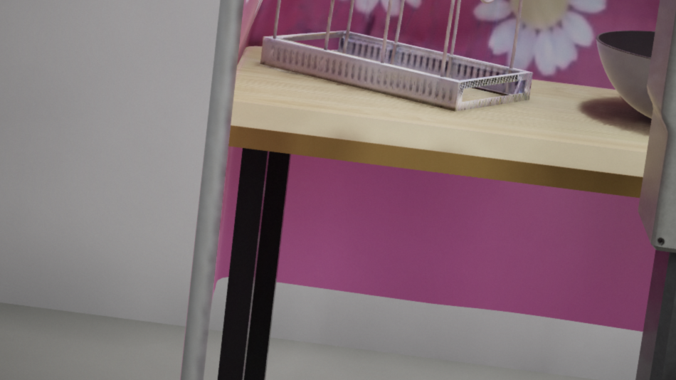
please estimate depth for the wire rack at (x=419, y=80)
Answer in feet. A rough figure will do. 9 ft.
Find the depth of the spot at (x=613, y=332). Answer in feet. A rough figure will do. 14 ft.
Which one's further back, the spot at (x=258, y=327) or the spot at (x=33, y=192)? The spot at (x=33, y=192).
